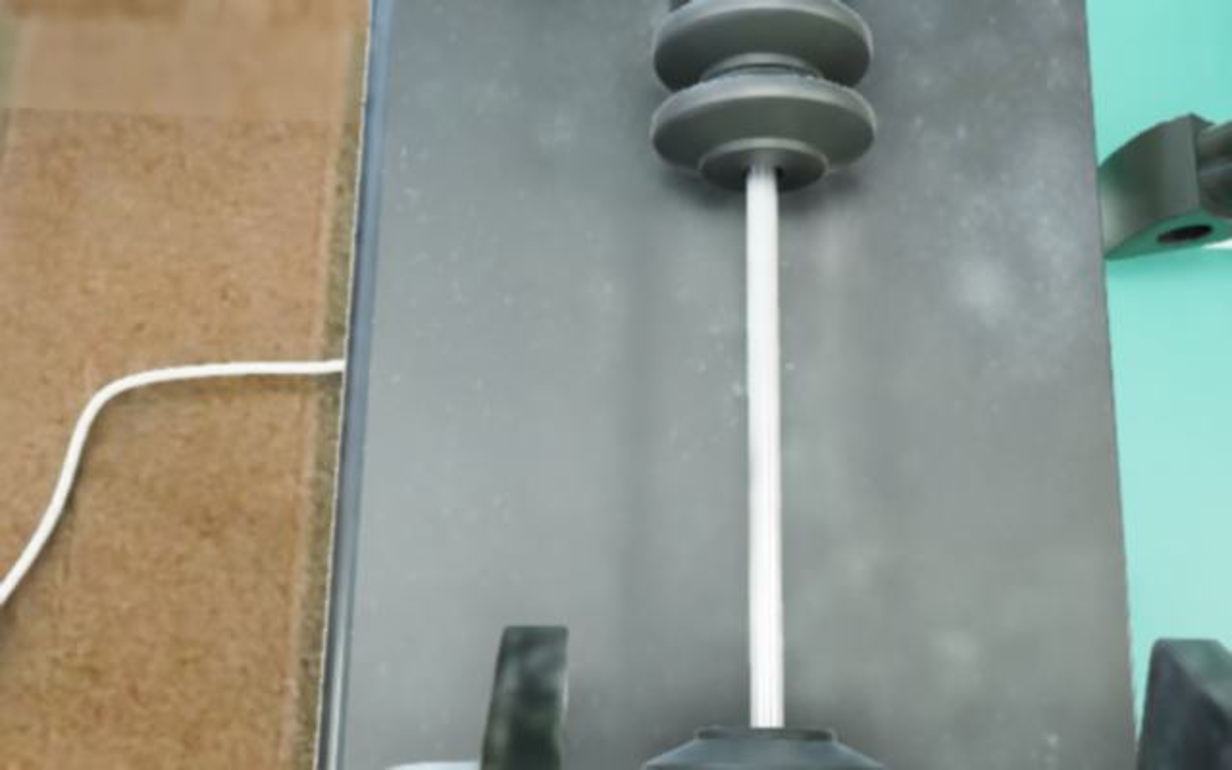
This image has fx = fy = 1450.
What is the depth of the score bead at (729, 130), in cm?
20.0
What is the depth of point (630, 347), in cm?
21.9
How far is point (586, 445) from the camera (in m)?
0.214
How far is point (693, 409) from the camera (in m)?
0.216
